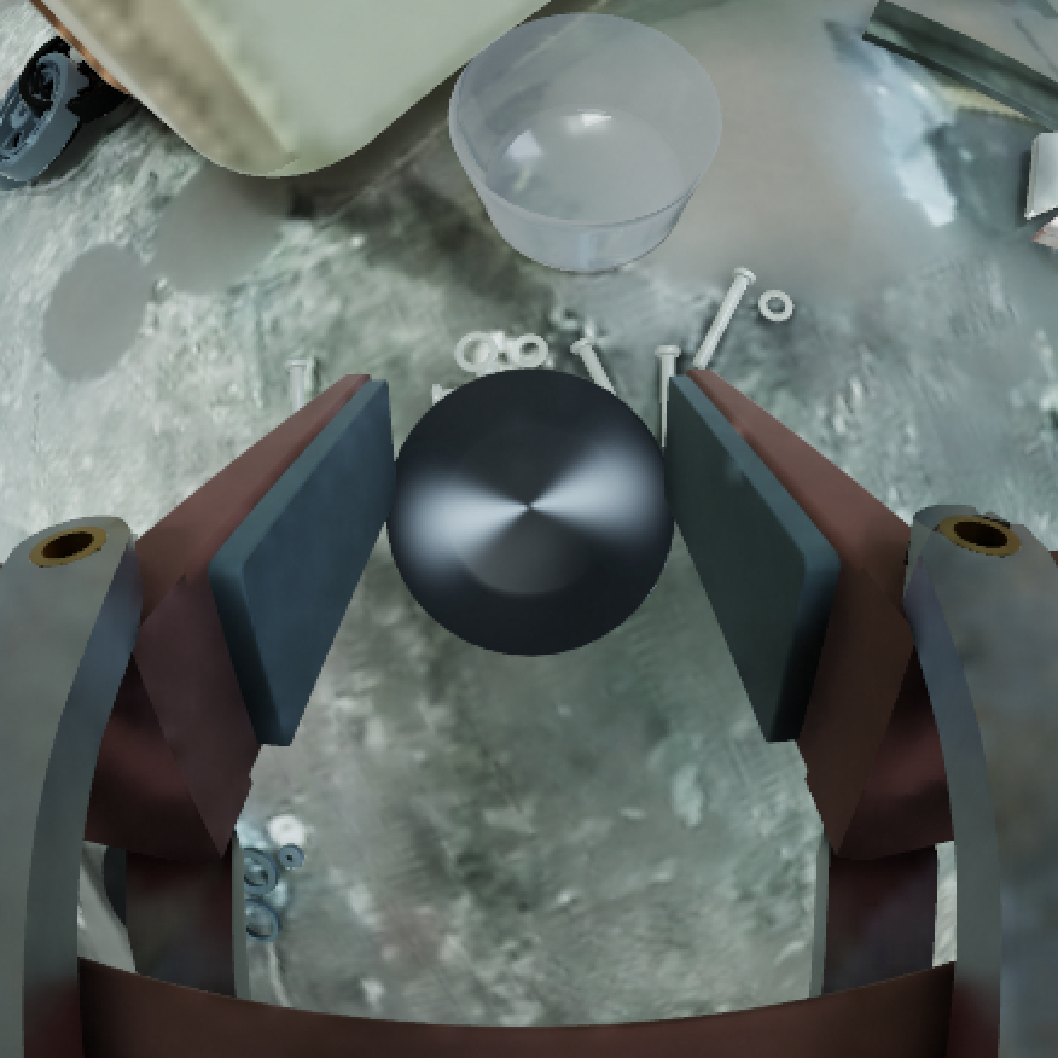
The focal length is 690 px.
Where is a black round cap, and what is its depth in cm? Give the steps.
Position in the image: (498, 501)
Opposite edges: (509, 654), (555, 369)
Size in the image = sqrt((555 - 509)^2 + (654 - 369)^2) = 289 px
Real size ≈ 4.6 cm
Depth = focal length * real size / size in the image = 690 * 4.6 / 289 = 11.0 cm
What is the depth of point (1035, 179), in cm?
17.5
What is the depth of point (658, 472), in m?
0.109
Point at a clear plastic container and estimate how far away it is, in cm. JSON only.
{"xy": [585, 192], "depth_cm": 19.1}
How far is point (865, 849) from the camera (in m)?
0.044
